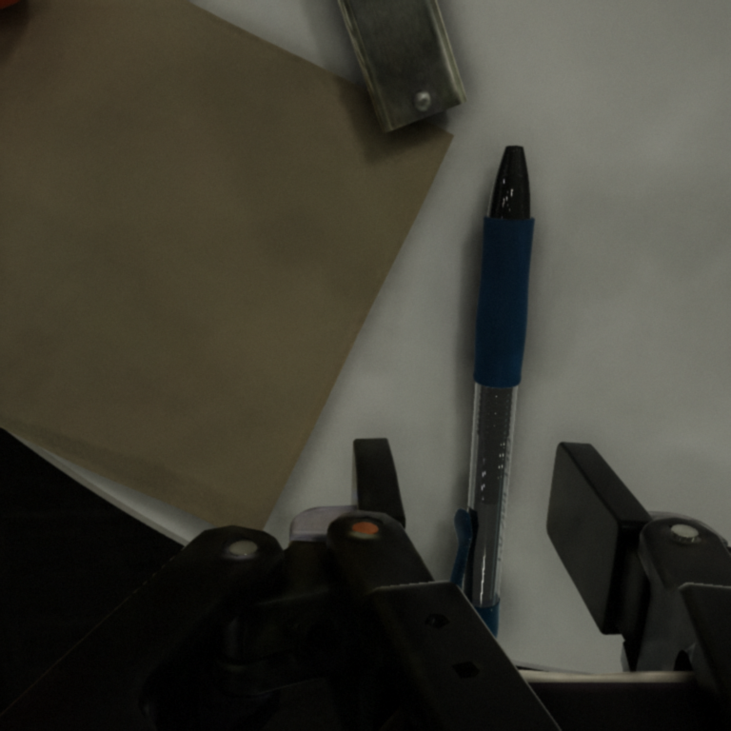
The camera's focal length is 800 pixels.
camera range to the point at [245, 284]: 18.7 centimetres.
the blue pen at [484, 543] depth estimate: 20.0 centimetres.
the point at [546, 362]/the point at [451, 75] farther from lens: The point at [546, 362].
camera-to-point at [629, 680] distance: 9.5 centimetres.
